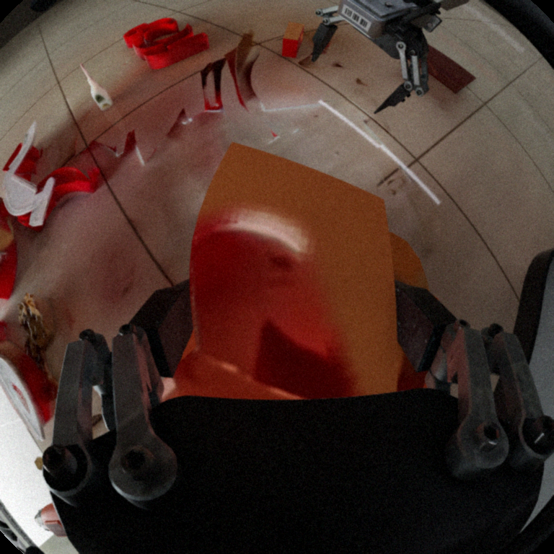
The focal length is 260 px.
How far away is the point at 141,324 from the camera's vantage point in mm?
72

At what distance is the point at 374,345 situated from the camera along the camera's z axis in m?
0.095

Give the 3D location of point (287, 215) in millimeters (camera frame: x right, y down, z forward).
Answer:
(4, -25, 102)

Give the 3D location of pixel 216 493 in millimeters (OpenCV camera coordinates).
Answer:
(-9, 32, 28)

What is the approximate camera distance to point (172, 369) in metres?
0.078

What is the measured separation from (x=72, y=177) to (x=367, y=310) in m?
0.485

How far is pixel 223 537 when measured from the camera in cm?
2.1

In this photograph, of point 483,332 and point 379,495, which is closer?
point 379,495

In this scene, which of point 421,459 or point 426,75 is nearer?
point 421,459

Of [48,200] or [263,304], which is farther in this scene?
[48,200]

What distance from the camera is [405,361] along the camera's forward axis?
165mm

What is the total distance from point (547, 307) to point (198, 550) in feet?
1.371

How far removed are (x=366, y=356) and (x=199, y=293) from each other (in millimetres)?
69

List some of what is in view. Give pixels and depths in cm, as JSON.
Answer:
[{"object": "dark red board", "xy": [457, 81], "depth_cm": 41.6}, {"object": "white red curved strip", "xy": [22, 202], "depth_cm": 27.7}, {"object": "red letter shell", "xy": [171, 55], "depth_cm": 36.3}, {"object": "white glue bottle", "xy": [97, 91], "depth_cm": 31.1}, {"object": "white red sign letter", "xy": [23, 397], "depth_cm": 22.0}, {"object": "red tan rectangular block", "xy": [292, 36], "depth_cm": 35.3}]

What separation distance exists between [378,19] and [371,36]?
2.0 cm

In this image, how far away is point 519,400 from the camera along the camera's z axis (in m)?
0.031

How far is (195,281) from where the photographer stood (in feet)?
0.312

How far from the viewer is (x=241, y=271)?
0.097m
